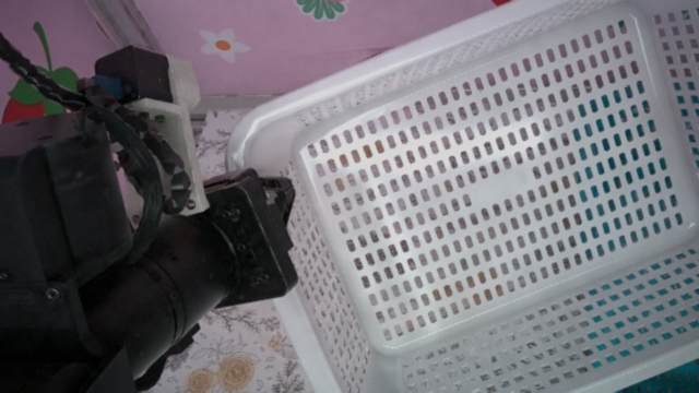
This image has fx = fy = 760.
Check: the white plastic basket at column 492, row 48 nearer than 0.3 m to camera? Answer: No.
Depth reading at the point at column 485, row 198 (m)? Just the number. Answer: 0.576
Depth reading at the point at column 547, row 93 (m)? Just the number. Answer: 0.563
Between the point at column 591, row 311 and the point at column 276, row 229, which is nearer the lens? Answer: point at column 276, row 229
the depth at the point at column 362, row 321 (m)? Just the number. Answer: 0.589
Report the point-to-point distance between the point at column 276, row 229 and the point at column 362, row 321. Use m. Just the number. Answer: 0.212
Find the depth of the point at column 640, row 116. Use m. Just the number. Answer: 0.573
